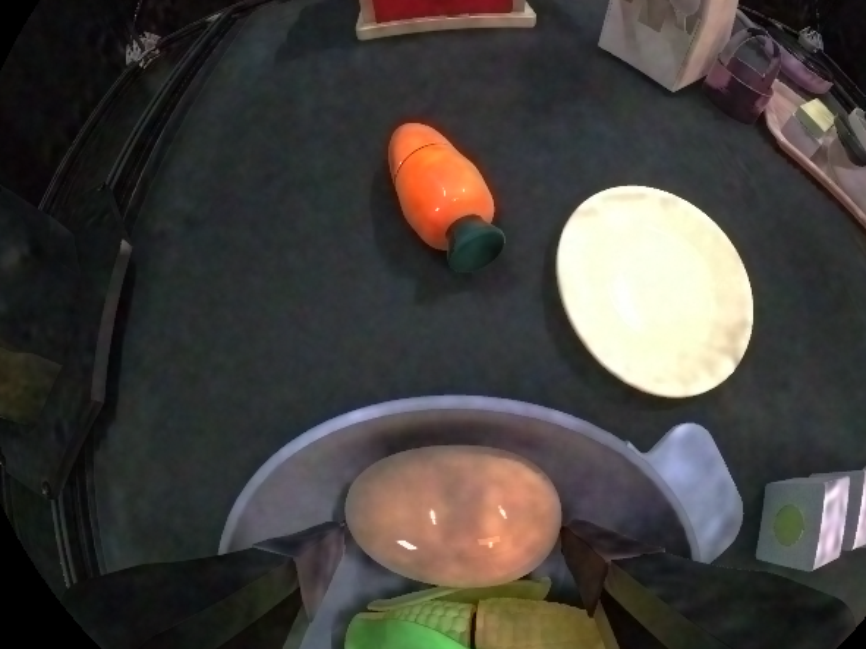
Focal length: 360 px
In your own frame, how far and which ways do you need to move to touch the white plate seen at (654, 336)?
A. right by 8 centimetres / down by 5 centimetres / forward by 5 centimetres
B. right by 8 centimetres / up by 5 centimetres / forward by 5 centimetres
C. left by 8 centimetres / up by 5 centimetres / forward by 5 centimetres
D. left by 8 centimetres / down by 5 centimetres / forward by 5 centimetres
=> B.
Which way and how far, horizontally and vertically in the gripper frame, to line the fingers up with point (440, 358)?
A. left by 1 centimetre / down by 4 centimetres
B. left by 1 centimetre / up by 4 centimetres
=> B.
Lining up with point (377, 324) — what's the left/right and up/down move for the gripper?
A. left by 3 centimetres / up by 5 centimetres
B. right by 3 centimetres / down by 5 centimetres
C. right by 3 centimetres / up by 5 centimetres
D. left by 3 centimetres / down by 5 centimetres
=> A.
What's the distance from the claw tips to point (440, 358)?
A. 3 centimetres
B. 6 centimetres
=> B.
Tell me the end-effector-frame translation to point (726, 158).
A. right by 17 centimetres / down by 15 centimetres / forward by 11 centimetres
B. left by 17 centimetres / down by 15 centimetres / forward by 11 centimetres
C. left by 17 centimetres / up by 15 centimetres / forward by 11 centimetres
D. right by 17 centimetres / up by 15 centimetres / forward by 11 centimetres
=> D.
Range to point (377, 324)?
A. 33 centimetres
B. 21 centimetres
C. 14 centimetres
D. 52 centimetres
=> C.
